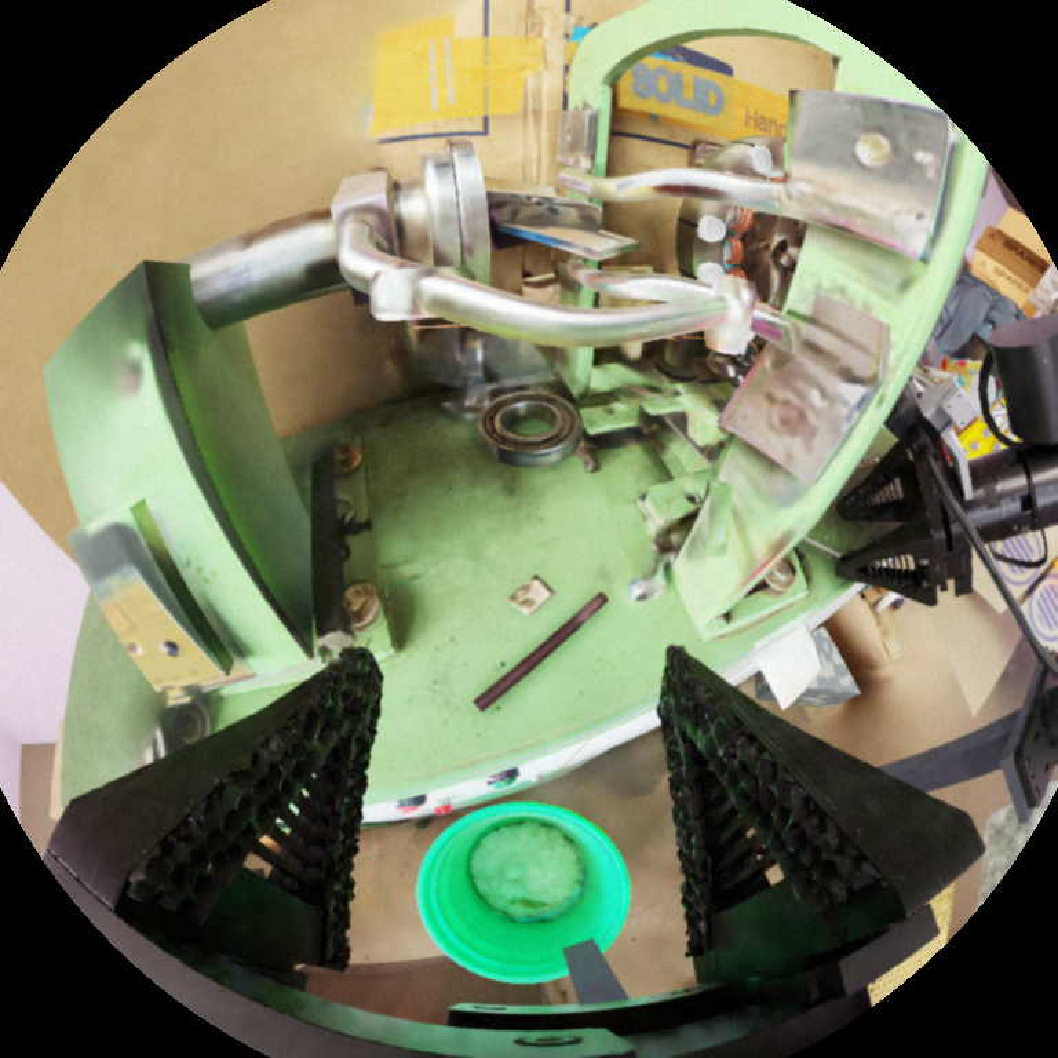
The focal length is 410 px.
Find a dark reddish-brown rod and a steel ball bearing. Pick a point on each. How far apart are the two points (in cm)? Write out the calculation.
Dark reddish-brown rod: at (591, 610), depth: about 21.9 cm
Steel ball bearing: at (536, 404), depth: about 31.6 cm
Offset across the image: about 14.8 cm
Depth offset = 31.6 - 21.9 = 9.7 cm
Distance = sqrt(offset across the image^2 + depth offset^2) = sqrt(14.8^2 + 9.7^2) = 17.7 cm
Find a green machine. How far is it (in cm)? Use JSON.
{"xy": [842, 346], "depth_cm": 8.6}
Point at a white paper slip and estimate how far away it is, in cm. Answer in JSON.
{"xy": [801, 660], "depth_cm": 22.3}
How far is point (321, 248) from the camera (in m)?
0.112
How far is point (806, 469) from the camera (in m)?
0.111
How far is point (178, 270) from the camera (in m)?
0.087
